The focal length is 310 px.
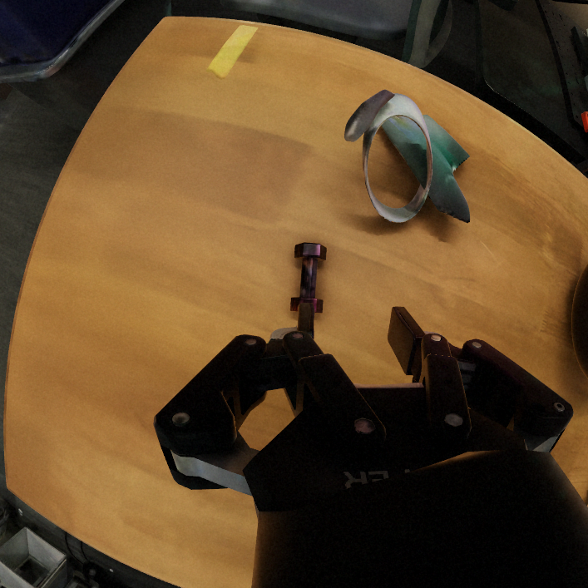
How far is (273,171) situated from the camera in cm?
23.3

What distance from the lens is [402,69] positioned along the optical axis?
245mm

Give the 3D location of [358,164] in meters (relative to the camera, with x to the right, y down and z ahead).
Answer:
(0.053, -0.107, 0.236)

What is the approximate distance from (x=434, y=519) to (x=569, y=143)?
1.535 feet

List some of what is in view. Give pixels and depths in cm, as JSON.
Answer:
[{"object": "small dark dumbbell", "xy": [313, 251], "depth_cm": 20.9}, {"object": "teal white ring", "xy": [432, 175], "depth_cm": 20.8}]

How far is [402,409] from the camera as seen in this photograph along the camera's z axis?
85 mm

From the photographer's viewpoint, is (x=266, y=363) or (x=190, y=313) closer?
(x=266, y=363)

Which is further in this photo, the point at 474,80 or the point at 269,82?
the point at 474,80

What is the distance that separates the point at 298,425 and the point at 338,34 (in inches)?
31.24

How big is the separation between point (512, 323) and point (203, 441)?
0.905 ft

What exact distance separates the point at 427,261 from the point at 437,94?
0.594 feet

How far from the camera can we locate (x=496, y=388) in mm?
100

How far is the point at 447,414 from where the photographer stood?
0.237 feet

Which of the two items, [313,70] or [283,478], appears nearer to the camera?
[283,478]

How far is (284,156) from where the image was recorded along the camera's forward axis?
9.21 inches

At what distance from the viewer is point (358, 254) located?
231mm

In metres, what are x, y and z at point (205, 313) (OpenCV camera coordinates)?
(-0.066, 0.014, 0.224)

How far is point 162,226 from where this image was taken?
22.7cm
